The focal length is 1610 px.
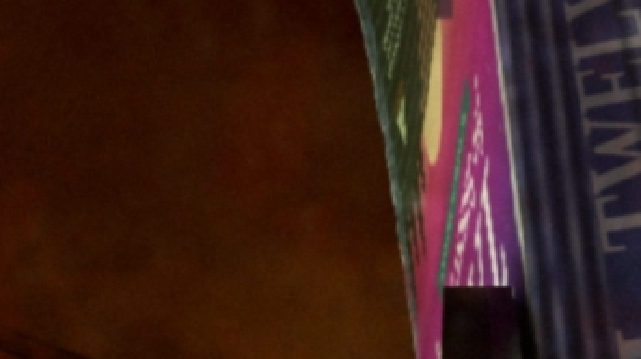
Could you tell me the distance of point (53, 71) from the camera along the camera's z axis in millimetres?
392

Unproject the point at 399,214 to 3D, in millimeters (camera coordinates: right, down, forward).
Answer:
(14, 6, 283)

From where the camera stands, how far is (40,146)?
36.9 centimetres

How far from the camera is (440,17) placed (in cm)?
23.2

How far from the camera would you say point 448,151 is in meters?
0.227

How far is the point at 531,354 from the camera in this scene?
0.155 m

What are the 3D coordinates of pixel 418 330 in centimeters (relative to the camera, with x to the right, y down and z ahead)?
(1.6, 2.5, 26.6)

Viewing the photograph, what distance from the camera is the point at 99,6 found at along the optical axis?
16.36 inches

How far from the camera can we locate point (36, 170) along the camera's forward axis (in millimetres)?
362

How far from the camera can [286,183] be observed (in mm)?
362

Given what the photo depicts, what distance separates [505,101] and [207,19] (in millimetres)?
246

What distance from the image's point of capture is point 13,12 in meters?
0.412

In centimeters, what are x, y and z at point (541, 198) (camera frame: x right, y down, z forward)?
(2.2, 0.2, 16.3)

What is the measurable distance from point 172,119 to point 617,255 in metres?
0.232

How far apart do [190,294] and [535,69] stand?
0.171 metres
